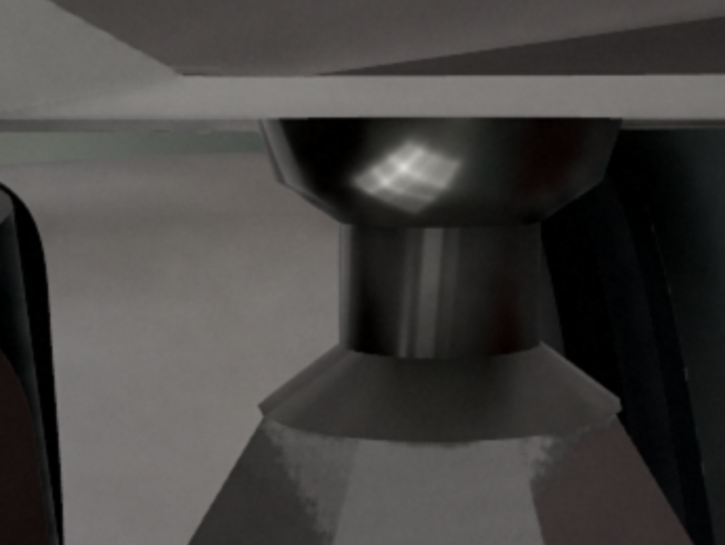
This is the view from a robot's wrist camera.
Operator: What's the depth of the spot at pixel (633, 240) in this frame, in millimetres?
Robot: 1164 millimetres
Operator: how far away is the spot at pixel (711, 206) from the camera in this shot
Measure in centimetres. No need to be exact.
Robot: 119 centimetres
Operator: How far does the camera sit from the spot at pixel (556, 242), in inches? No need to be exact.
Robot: 47 inches
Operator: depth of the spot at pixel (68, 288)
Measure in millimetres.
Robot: 1048 millimetres
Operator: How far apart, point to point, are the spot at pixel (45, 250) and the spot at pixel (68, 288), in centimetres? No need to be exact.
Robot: 4 centimetres
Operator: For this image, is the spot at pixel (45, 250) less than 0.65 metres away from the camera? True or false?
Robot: false
